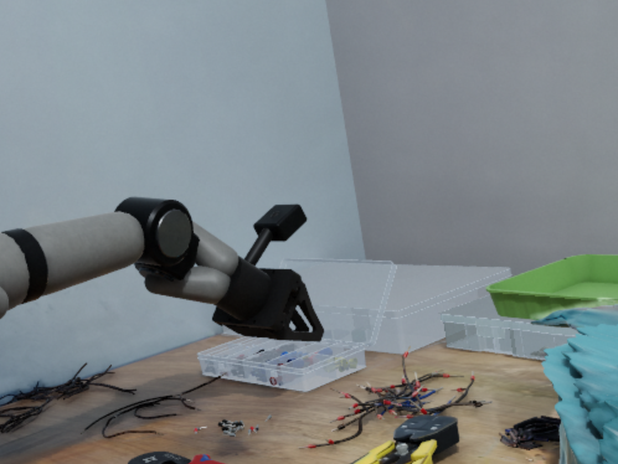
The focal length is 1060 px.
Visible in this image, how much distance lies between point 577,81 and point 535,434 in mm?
576

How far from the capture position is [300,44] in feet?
5.35

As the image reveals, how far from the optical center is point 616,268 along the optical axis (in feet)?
4.12

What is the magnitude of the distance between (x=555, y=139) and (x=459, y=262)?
0.26 metres

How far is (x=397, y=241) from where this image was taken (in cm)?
165.2

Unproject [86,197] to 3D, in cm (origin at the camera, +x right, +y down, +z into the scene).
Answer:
(-29.5, -4.5, 139.6)

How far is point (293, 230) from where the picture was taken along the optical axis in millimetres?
1126

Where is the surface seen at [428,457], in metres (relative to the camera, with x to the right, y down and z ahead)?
(0.096, 0.181, 0.855)

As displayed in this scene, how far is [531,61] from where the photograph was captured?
4.568 ft

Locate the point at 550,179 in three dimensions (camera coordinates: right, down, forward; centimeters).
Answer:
(31.5, -6.9, 140.9)

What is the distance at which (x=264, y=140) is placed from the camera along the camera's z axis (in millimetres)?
1586

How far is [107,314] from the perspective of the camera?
1.42 meters

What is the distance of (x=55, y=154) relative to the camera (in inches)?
53.85

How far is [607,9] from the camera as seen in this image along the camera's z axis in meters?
1.29
